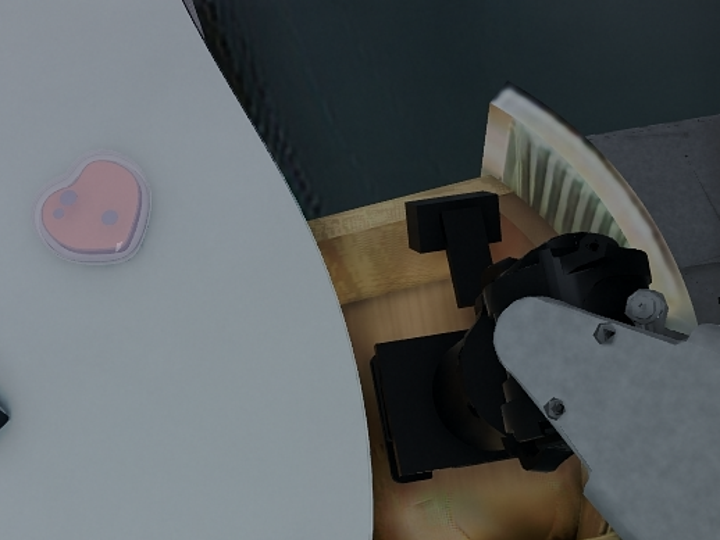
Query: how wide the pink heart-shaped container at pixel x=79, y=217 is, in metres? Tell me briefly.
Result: Best guess: 0.053 m.
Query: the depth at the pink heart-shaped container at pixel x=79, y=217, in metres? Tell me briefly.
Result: It's roughly 0.449 m from the lens.
